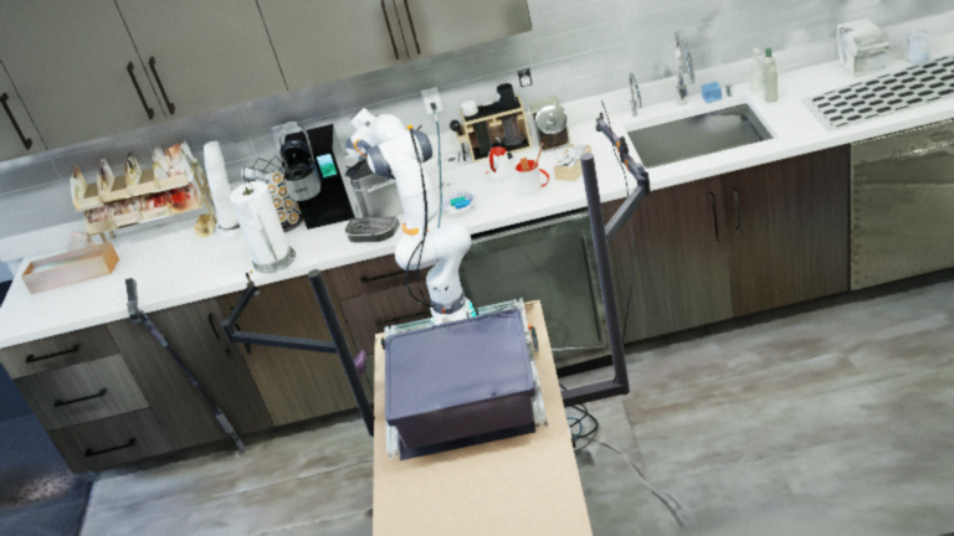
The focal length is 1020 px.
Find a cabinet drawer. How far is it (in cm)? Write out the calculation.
Pixel: (50, 403)
Edge pixels: (28, 405), (136, 379)
Size in pixels = √((136 − 28)² + (405 − 379)²) = 111 px
Real size ≈ 45.9 cm
Distance from the camera = focal length × real size ÷ size in pixels = 1020 × 45.9 ÷ 111 = 421.8 cm
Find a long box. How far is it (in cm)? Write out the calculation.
Pixel: (87, 263)
Edge pixels: (22, 280), (117, 255)
Size in pixels = √((117 − 22)² + (280 − 255)²) = 98 px
Real size ≈ 38.1 cm
Distance from the camera = focal length × real size ÷ size in pixels = 1020 × 38.1 ÷ 98 = 396.6 cm
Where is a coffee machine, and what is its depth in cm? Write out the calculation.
Pixel: (314, 165)
Edge pixels: (305, 130), (328, 224)
Size in pixels = √((328 − 305)² + (224 − 130)²) = 97 px
Real size ≈ 40.4 cm
Distance from the camera = focal length × real size ÷ size in pixels = 1020 × 40.4 ÷ 97 = 424.8 cm
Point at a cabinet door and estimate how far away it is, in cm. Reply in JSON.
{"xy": [216, 357], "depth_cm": 415.3}
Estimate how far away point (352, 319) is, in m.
4.118
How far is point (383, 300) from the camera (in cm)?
408.3
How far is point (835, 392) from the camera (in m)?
4.006
